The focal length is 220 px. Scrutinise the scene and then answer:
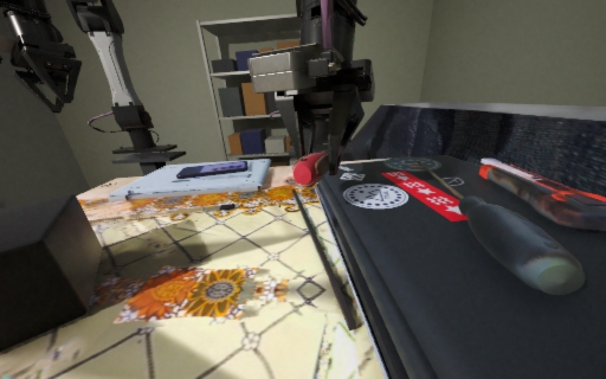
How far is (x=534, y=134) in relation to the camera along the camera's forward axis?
1.087 feet

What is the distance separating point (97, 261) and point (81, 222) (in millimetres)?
52

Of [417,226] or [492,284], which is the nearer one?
[492,284]

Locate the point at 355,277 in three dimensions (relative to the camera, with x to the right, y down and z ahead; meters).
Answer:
(0.047, 0.078, 0.191)

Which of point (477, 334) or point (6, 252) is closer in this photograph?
point (477, 334)

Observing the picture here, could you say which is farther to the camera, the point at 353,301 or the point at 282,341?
the point at 353,301

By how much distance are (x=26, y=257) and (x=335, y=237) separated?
0.271 metres

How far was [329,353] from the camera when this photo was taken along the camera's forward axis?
0.161 metres

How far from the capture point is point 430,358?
10.6 centimetres

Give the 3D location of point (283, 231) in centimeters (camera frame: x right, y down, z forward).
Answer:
(-2.8, 6.1, 31.4)

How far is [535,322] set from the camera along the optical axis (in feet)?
0.360

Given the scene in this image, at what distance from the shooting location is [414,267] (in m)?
0.150

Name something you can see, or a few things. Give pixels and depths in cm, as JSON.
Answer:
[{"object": "long screwdriver", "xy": [558, 277], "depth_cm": 10.9}, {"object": "long dark strip", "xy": [326, 265], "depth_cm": 23.6}, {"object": "red screwdriver", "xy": [307, 167], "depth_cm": 19.2}, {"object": "utility knife", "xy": [535, 192], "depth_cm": 20.7}, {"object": "black laptop", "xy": [368, 312], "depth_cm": 16.1}, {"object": "grey laptop back cover", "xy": [163, 177], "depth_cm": 53.2}]

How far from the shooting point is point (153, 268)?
10.16 inches

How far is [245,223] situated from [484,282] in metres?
0.292

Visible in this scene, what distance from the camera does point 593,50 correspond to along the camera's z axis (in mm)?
967

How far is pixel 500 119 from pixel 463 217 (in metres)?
0.333

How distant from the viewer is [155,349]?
17.0cm
